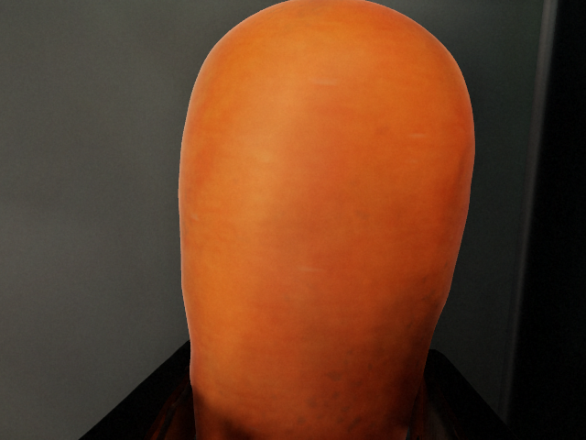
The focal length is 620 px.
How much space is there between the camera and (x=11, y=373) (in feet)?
0.441

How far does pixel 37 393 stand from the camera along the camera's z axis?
13.5 cm

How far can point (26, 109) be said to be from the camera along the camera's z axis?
0.407ft

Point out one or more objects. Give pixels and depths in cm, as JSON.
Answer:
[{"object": "orange carrot", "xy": [312, 115], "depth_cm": 6.2}]

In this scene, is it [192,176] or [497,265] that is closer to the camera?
[192,176]

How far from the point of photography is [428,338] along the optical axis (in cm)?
7.8

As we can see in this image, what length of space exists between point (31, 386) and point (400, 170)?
0.347 ft

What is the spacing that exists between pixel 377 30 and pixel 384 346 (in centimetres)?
3.4

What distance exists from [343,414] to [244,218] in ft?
0.083

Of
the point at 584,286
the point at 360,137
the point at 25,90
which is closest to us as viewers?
the point at 360,137

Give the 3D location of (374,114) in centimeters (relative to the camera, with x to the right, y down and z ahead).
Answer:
(0.8, -1.1, 6.2)

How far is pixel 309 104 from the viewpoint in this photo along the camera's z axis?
0.062 meters

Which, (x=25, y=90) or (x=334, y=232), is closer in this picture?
(x=334, y=232)

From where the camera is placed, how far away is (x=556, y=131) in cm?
11.4

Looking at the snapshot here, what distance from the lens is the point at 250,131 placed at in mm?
64

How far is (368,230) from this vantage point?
64mm

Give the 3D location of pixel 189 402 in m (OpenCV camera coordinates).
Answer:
(-0.013, 0.023, 0.080)

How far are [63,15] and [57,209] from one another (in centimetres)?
3.8
